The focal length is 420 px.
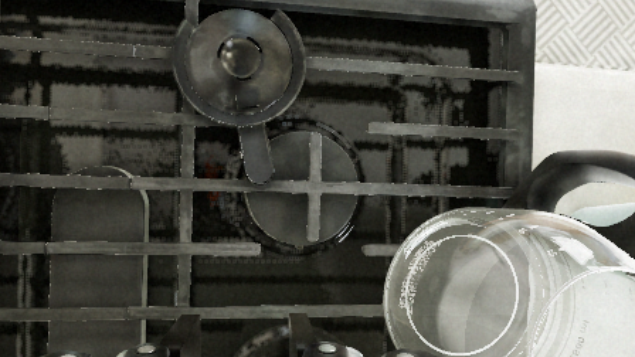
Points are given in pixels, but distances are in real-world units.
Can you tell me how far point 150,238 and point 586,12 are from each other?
170.2cm

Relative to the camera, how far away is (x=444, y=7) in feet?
1.25

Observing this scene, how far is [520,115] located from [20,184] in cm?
41.6

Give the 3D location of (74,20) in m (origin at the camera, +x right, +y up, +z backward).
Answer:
(-0.206, 0.132, -0.337)

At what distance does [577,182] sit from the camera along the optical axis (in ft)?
1.14

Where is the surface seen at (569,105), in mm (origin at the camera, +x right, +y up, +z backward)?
(241, 70, -453)

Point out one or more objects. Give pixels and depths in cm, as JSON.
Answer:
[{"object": "glass coffee carafe", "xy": [529, 288], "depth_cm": 24.6}, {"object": "black lid", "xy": [241, 60], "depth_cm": 33.1}]

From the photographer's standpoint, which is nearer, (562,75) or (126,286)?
(126,286)

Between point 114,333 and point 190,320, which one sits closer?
point 190,320

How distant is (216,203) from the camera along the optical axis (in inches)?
15.27

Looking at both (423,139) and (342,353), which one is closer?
(342,353)

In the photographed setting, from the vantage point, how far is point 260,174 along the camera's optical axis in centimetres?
32.3

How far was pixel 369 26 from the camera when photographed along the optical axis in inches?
15.96

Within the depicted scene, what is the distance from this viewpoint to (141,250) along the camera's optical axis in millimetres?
311

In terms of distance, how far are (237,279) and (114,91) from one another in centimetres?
20.6

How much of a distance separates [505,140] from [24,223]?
0.43 m

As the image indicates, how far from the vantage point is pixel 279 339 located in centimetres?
39.5

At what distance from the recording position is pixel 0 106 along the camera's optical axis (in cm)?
28.8
